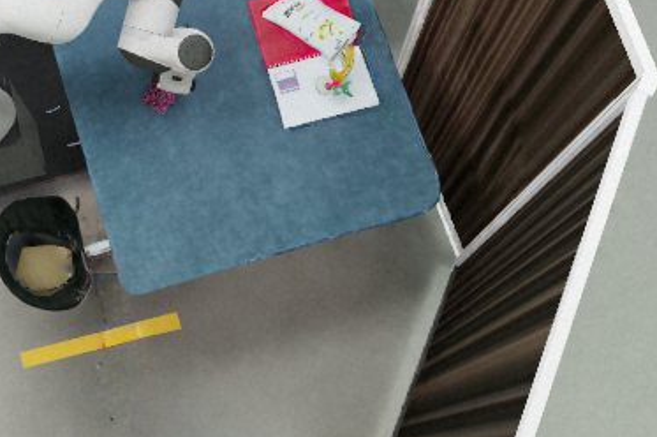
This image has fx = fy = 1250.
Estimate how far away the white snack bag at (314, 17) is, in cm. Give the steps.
Actual span: about 9.9 cm
Edge pixels: (300, 38), (324, 3)
Span in pixels = sqrt((324 - 300)^2 + (38 - 3)^2) = 42 px
Distance = focal length * actual span / span in pixels = 1250 * 9.9 / 42 = 294.6 cm
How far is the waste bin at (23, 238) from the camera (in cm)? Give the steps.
Actual span: about 30.1 cm
Edge pixels: (24, 197), (55, 311)
Span in pixels = sqrt((55 - 24)^2 + (311 - 197)^2) = 118 px
Distance = focal length * actual span / span in pixels = 1250 * 30.1 / 118 = 318.9 cm
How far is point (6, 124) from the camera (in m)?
2.752
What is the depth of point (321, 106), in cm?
277.9
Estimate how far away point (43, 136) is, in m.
3.358
